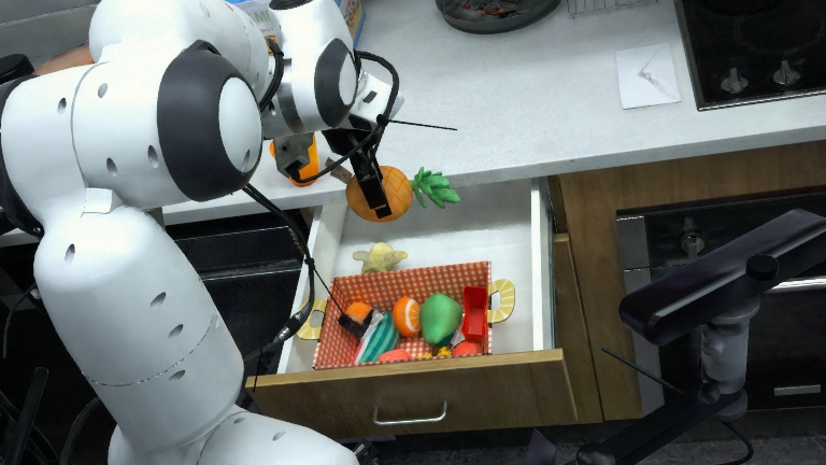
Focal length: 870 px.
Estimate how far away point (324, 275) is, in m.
1.499
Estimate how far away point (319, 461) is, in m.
0.728
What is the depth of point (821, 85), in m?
1.315
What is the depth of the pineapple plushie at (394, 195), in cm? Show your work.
Physical span: about 7.4 cm
Opposite edges: (394, 219), (395, 168)
Span in pixels = sqrt((395 - 394)^2 + (219 - 168)^2) = 51 px
Depth = focal length * physical span / span in pixels = 870 * 7.4 / 51 = 126.2 cm
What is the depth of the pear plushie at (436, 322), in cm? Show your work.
Physical span: about 7.7 cm
Opposite edges: (426, 343), (449, 297)
Span in pixels = sqrt((449 - 426)^2 + (343 - 297)^2) = 51 px
Depth = focal length * physical span / span in pixels = 870 * 7.7 / 51 = 131.4 cm
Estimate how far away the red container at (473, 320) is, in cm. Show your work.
Physical span: about 8.0 cm
Opposite edges: (472, 340), (475, 287)
Span in pixels = sqrt((475 - 472)^2 + (340 - 287)^2) = 53 px
Depth = focal length * physical span / span in pixels = 870 * 8.0 / 53 = 131.3 cm
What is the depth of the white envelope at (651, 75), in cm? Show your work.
Physical span: about 8.9 cm
Opposite edges: (618, 80), (674, 72)
Span in pixels = sqrt((674 - 618)^2 + (80 - 72)^2) = 57 px
Depth = focal length * physical span / span in pixels = 870 * 8.9 / 57 = 135.8 cm
